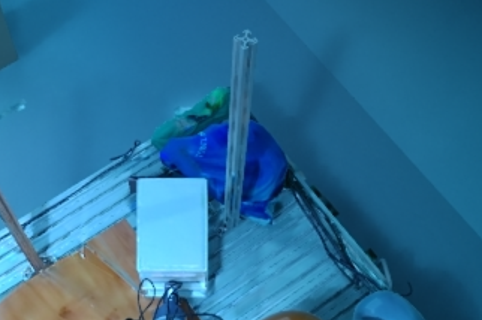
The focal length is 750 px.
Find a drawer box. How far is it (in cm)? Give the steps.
Location: (157, 237)
Opposite edges: (172, 178), (172, 279)
Span in pixels = 279 - 178 = 101 px
Actual span ~ 25.3 cm
Distance = focal length * actual span / span in pixels = 750 * 25.3 / 101 = 187.9 cm
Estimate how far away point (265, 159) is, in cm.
190.6
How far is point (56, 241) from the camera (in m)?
1.97
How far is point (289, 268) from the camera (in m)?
1.94
